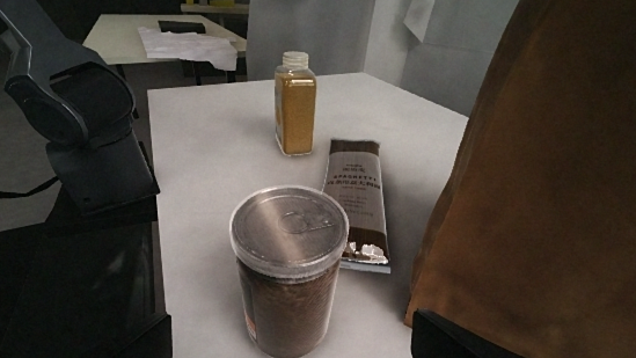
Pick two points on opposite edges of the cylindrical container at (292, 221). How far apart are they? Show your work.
True size ≈ 6.3 cm
Edges: (238, 272), (338, 272)
Apparent size = 338 - 238 = 100 px
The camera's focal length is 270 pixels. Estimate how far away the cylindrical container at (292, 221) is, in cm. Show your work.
Distance = focal length · true size / apparent size = 270 · 6.3 / 100 = 17.0 cm
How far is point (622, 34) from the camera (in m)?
0.10
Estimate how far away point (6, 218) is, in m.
1.38
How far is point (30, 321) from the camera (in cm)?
26.6
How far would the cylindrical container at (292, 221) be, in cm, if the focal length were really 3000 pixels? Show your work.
Distance = focal length · true size / apparent size = 3000 · 6.3 / 100 = 189.0 cm
